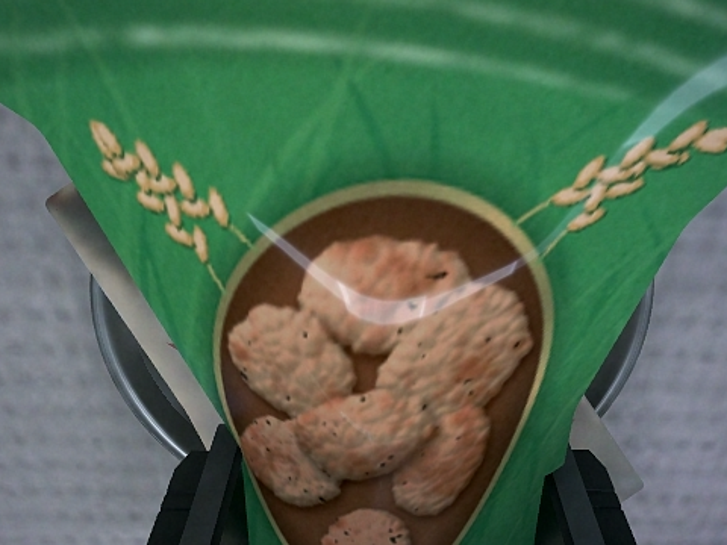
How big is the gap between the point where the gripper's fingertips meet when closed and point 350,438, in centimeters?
4.3

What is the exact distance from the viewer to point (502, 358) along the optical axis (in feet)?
0.326

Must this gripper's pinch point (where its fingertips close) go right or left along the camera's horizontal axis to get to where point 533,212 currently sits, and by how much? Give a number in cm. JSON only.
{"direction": "right", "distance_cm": 1.7}

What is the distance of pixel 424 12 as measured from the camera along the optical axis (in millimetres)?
83

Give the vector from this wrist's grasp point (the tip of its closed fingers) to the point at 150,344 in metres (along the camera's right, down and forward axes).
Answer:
(-0.054, -0.023, 0.015)

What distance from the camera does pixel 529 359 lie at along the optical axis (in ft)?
0.336

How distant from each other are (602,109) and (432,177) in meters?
0.023

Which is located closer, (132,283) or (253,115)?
(253,115)

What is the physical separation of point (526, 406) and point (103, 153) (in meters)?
0.073

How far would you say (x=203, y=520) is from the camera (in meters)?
0.118

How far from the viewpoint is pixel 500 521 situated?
0.123 metres

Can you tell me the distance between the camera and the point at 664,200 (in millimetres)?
96

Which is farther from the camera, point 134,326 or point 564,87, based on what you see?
point 134,326

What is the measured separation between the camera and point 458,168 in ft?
0.288

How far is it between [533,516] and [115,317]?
4.43 inches

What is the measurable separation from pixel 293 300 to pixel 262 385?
2.0 centimetres

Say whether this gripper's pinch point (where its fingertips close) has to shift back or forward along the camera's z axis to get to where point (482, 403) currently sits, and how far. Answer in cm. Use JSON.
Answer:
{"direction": "back", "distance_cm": 4.0}

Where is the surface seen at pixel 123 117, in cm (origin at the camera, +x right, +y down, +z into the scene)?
(-3.1, -2.0, 8.9)

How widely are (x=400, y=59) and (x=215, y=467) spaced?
0.082 m

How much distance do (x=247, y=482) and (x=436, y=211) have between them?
71 mm

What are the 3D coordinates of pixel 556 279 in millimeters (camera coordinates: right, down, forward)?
(27, 1, 95)

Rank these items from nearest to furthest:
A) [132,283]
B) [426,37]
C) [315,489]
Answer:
[426,37]
[315,489]
[132,283]

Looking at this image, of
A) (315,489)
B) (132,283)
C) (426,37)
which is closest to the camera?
(426,37)

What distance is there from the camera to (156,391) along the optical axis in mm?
193

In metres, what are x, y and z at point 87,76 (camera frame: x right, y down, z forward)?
(-0.035, -0.025, 0.088)

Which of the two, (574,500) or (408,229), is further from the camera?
(574,500)

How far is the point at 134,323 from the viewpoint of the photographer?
0.155 m
